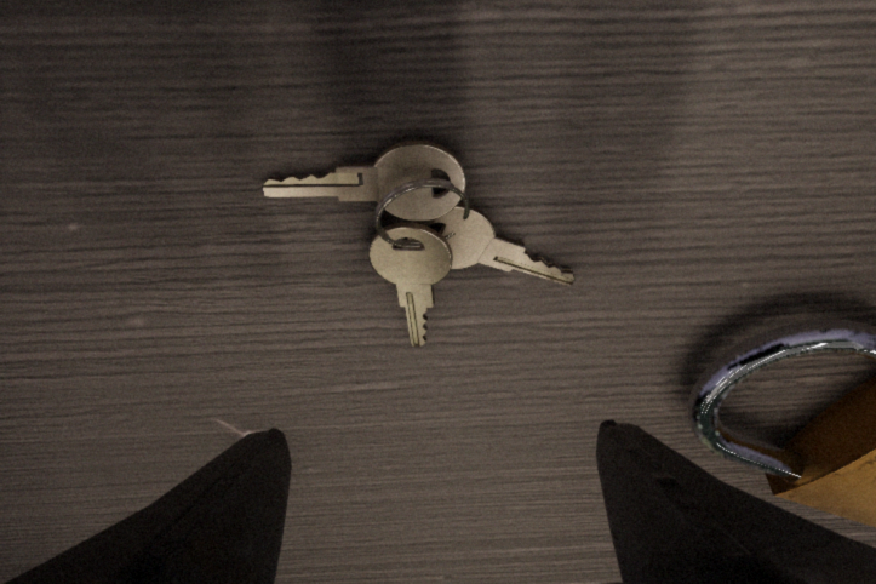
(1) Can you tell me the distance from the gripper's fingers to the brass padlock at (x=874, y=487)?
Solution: Estimated at 143 millimeters.
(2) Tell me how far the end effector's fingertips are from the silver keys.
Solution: Looks like 40 millimeters.
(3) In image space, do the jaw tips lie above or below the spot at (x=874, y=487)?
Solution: The jaw tips appear above the spot at (x=874, y=487) in the image.
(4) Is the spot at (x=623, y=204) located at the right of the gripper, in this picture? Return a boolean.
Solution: true
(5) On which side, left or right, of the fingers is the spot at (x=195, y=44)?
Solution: Left, I think.
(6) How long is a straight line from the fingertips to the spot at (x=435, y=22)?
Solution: My estimate: 71 millimeters.
